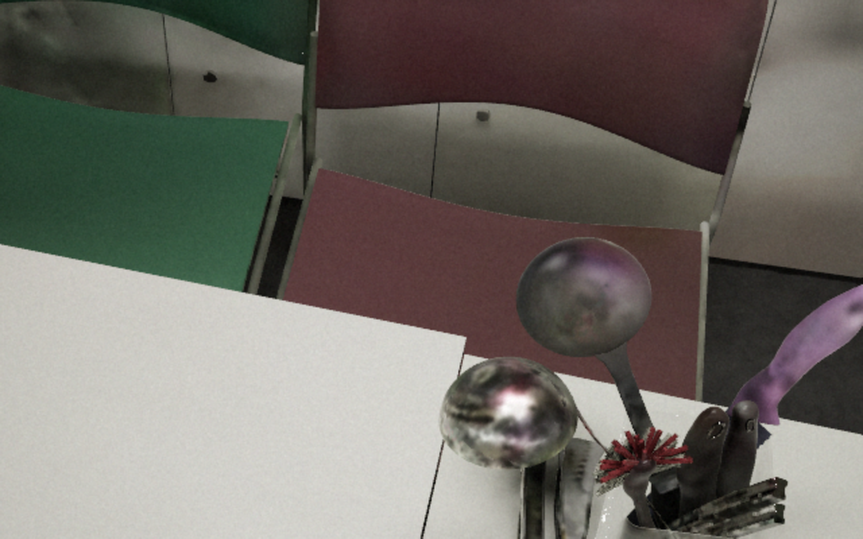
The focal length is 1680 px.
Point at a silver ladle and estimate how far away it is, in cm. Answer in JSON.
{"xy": [519, 406], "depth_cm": 104.6}
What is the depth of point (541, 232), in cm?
192.0
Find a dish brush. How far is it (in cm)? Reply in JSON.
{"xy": [638, 456], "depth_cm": 108.7}
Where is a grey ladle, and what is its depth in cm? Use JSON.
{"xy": [564, 291], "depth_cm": 112.8}
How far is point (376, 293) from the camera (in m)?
1.81
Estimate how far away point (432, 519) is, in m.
1.30
